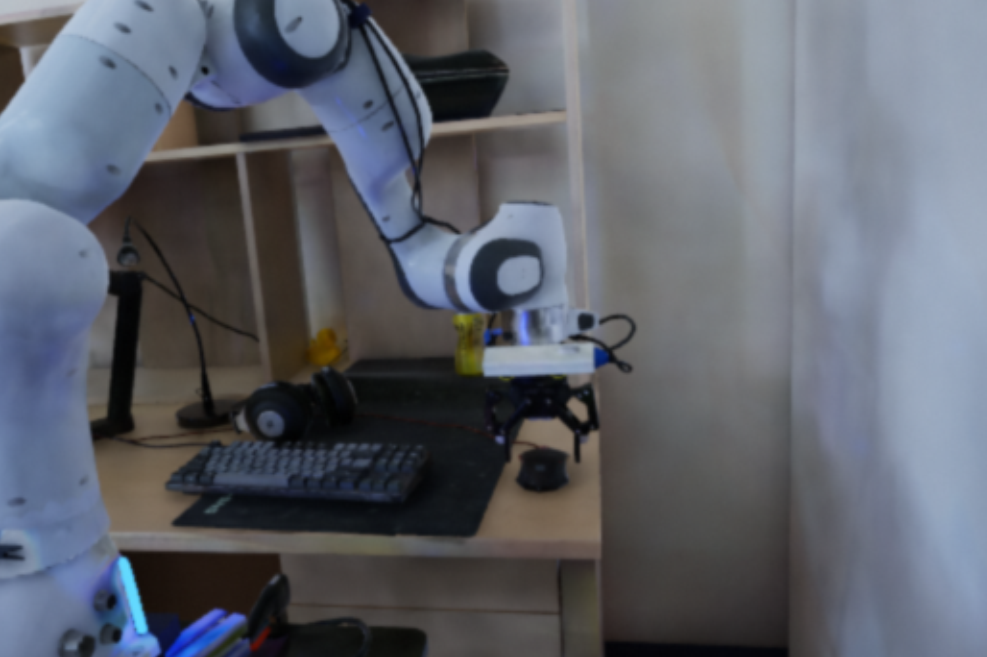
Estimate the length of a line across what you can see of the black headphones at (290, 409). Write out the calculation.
Real size ≈ 20.7 cm
Opposite edges: (232, 429), (352, 389)
Apparent size = √((352 − 232)² + (429 − 389)²) = 126 px
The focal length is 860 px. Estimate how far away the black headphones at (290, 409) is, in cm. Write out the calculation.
Depth = focal length × real size / apparent size = 860 × 20.7 / 126 = 141.3 cm
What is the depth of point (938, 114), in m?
0.805
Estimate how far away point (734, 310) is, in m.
1.703
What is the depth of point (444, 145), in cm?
170.2
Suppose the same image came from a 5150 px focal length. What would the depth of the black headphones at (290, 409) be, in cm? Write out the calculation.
Depth = focal length × real size / apparent size = 5150 × 20.7 / 126 = 846.1 cm
